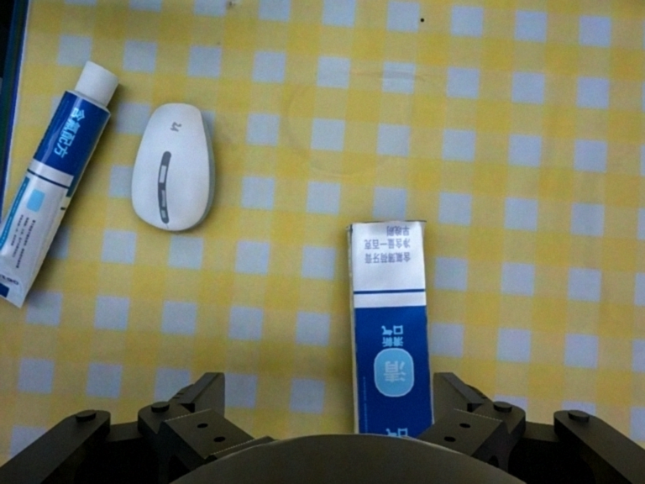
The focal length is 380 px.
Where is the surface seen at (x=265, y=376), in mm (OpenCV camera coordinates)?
(-46, 110, 313)

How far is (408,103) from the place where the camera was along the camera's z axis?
12.88 inches

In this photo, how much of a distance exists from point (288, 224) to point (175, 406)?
0.709ft

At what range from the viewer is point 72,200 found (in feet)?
1.05

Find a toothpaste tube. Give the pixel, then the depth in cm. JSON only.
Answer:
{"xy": [34, 223], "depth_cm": 29.1}

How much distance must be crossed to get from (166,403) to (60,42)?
0.35 meters

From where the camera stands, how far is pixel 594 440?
0.09 metres

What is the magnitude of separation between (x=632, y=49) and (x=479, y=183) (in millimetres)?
179

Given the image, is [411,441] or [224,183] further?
[224,183]

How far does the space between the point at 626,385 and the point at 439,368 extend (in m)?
0.15

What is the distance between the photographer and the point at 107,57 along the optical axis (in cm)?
32.7

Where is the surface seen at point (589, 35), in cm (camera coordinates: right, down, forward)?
(23.2, -17.8, 33.1)

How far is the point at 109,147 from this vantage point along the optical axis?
1.059 feet

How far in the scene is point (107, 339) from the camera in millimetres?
314

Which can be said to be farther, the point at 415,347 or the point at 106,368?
the point at 106,368

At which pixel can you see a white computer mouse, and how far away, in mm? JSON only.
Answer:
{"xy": [165, 158], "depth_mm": 289}

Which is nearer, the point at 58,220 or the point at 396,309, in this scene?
the point at 396,309

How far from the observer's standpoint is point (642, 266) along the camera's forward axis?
319 mm

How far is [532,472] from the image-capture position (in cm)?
10.4
